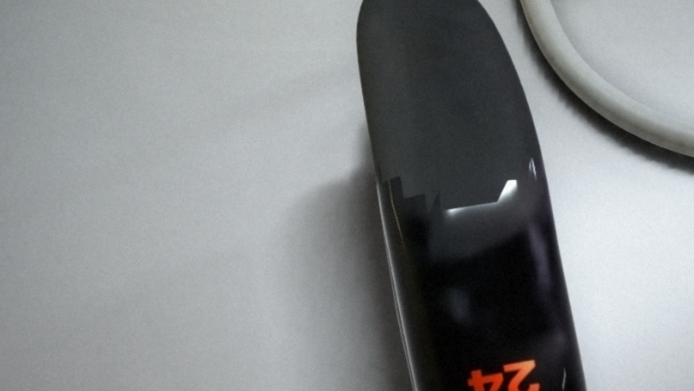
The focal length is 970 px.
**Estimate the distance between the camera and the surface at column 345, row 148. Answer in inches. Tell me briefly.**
Depth: 11.2 in.

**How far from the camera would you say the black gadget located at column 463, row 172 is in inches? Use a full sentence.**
The camera is 8.3 in from the black gadget located at column 463, row 172.

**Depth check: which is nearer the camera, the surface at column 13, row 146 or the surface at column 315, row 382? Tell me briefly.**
The surface at column 315, row 382 is closer.

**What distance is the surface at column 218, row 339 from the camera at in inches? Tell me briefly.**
The depth is 10.3 in.

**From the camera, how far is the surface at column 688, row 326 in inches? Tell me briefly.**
9.8 in from the camera.

